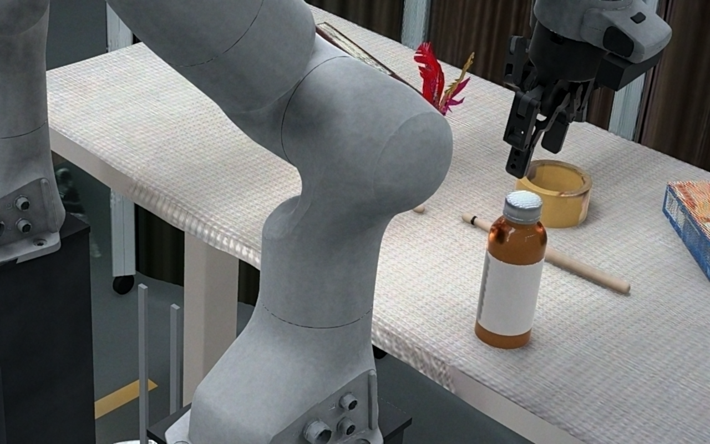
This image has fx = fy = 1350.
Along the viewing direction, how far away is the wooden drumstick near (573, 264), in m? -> 1.62 meters, roughly.
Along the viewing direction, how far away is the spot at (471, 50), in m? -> 2.31 meters, roughly.
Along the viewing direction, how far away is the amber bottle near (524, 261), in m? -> 1.42 meters, roughly.
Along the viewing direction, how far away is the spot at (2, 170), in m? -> 1.53 meters, roughly.
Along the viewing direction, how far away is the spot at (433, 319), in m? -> 1.51 meters, roughly.
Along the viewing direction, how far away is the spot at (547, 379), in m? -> 1.44 meters, roughly.
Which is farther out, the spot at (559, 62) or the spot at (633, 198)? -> The spot at (633, 198) is further.
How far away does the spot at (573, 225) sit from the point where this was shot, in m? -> The depth is 1.72 meters.
